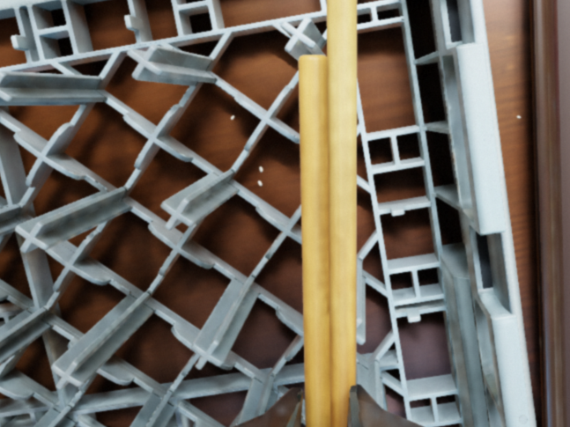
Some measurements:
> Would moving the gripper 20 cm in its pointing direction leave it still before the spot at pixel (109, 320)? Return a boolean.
false
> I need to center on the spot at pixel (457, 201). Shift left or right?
right
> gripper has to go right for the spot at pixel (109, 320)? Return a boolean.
false
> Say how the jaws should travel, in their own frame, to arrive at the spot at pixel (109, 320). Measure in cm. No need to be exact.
left: 10 cm, down: 1 cm, forward: 8 cm
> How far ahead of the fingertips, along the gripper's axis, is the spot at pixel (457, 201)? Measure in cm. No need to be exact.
8 cm
